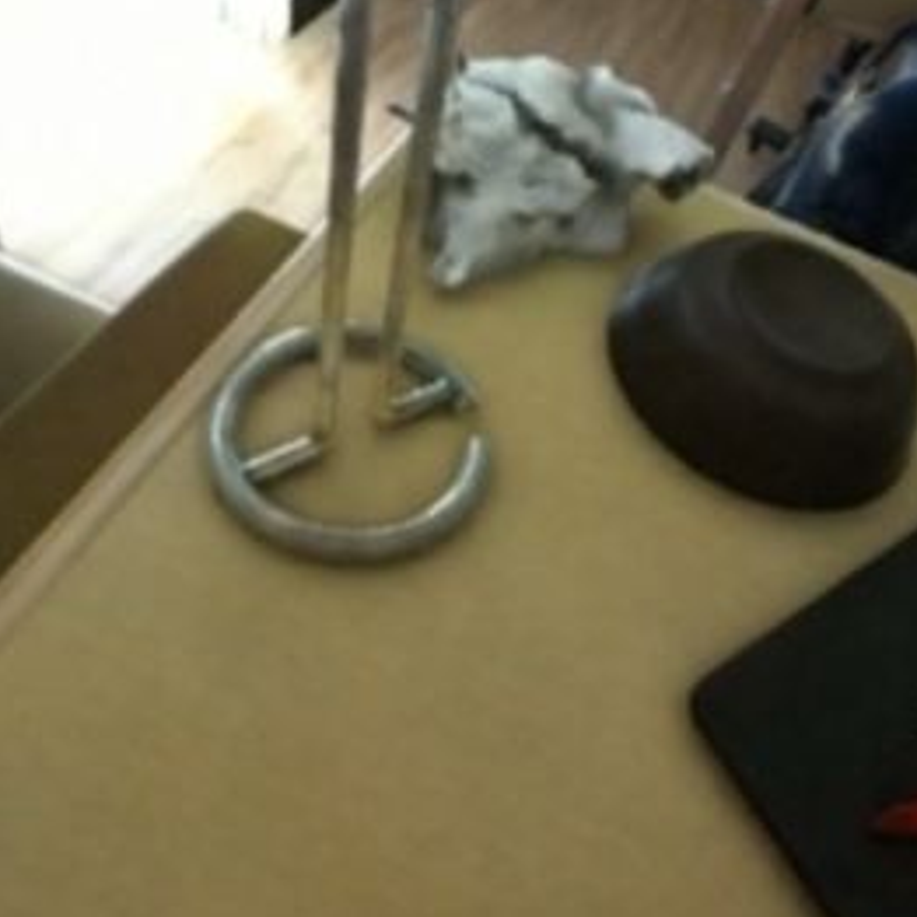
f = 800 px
What does the bowl measure across? roughly 18.3 centimeters
Which is at a greater distance from the camera, the steel paper towel holder or the bowl? The farther one is the bowl.
i need the depth for the white towel at column 547, row 155 Close to 50.0 centimeters.
